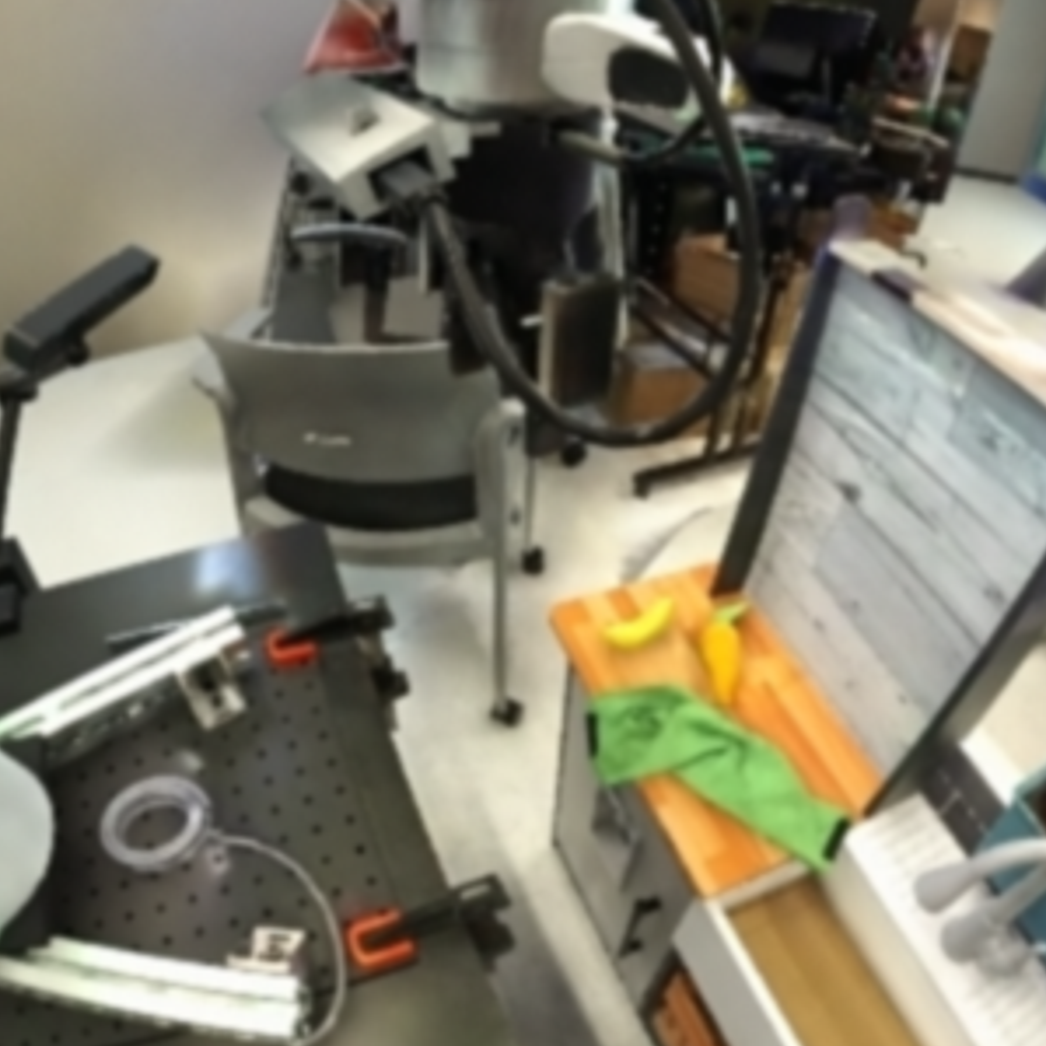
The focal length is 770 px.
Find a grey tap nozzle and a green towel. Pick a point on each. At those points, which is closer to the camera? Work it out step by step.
Grey tap nozzle: at (956, 879), depth ≈ 52.3 cm
Green towel: at (774, 809), depth ≈ 72.5 cm
Comparison: 52.3 < 72.5
Closer to the camera: grey tap nozzle
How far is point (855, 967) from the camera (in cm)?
71.9
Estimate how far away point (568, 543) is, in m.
1.846
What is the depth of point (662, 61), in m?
0.237
